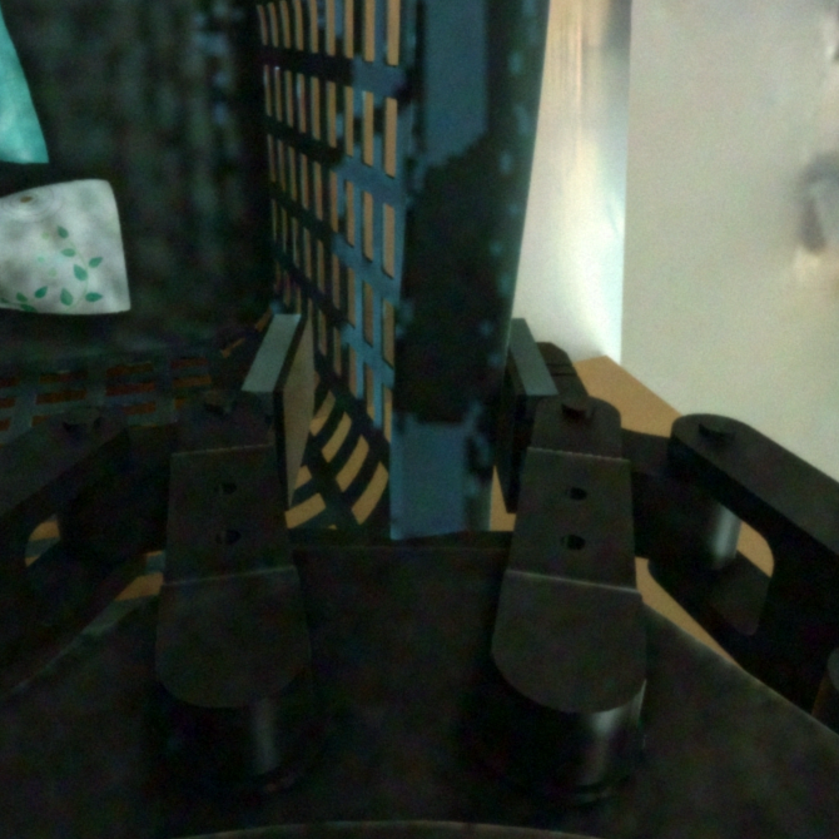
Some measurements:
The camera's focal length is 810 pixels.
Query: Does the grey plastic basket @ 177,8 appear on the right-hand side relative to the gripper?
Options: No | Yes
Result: No
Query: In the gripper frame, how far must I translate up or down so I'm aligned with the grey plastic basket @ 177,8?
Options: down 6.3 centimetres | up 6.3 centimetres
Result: up 6.3 centimetres
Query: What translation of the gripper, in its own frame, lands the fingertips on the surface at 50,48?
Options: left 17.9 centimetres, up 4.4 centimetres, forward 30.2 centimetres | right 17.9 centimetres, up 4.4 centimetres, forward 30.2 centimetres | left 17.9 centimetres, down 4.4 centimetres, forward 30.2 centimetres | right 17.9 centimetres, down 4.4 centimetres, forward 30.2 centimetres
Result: left 17.9 centimetres, up 4.4 centimetres, forward 30.2 centimetres
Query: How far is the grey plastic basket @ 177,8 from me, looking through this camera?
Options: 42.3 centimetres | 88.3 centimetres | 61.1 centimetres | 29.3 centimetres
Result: 42.3 centimetres
